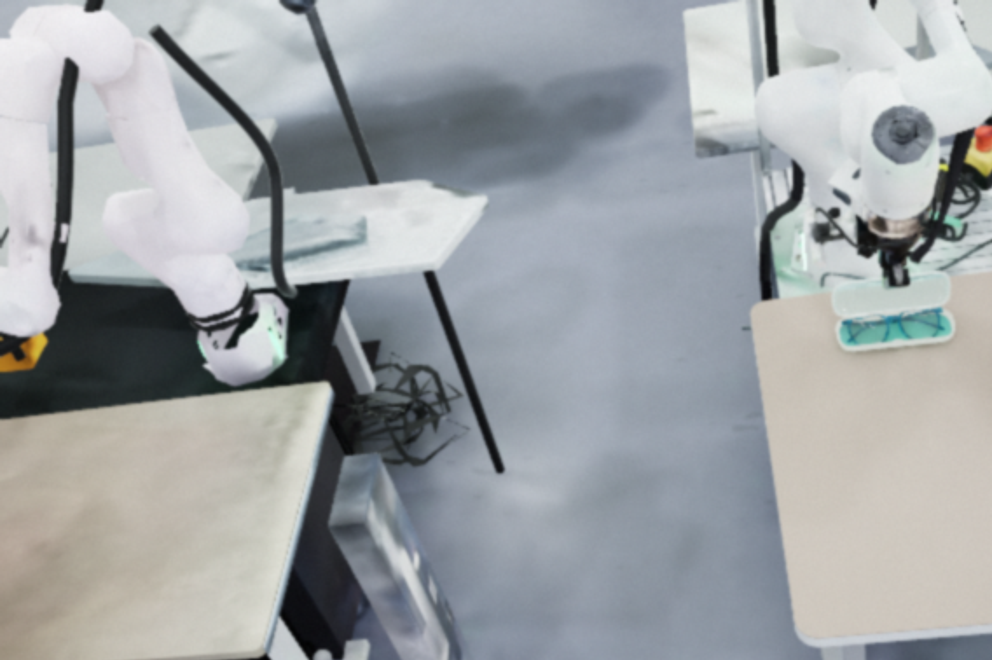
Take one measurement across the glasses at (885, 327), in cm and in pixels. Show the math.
Actual size ≈ 12.7 cm
Endpoints: (849, 331), (939, 322)
Size in the image = √((939 − 849)² + (331 − 322)²) = 90 px
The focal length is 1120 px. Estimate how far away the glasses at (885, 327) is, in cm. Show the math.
Depth = focal length × actual size ÷ size in the image = 1120 × 12.7 ÷ 90 = 158.0 cm
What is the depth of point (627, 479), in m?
2.694
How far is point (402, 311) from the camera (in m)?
3.328
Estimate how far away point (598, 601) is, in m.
2.461
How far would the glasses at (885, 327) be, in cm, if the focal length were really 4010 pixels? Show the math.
Depth = focal length × actual size ÷ size in the image = 4010 × 12.7 ÷ 90 = 565.9 cm
